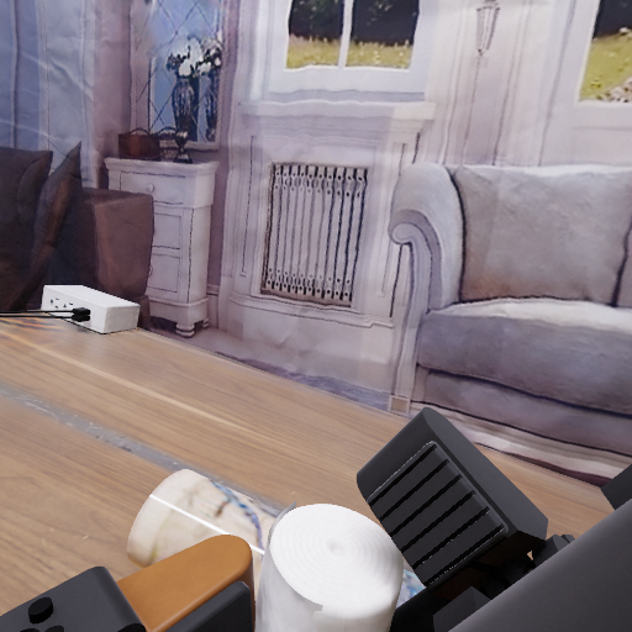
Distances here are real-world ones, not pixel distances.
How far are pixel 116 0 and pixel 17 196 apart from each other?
377mm

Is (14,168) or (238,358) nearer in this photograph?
(238,358)

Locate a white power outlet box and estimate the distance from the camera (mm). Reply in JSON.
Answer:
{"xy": [112, 312], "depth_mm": 636}

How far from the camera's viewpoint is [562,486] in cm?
47.5

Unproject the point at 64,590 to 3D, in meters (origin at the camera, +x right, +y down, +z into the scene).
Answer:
(-0.050, 0.055, 0.081)

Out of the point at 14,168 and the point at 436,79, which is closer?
the point at 436,79

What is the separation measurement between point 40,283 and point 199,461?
0.604 meters

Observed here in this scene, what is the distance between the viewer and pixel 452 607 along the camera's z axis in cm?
3.7

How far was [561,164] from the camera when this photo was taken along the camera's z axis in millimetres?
464

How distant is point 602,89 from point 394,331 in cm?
35.4

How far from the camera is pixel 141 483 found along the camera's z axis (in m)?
0.326

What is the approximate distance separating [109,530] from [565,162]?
56.2 cm

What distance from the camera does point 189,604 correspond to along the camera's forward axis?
3.31 inches

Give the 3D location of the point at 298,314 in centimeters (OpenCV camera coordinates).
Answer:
(-2.6, -0.3, 59.3)

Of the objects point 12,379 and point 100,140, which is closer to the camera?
point 12,379

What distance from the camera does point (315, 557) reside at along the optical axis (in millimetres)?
94

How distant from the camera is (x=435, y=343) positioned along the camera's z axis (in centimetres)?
53.8

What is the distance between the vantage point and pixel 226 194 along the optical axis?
60.9cm
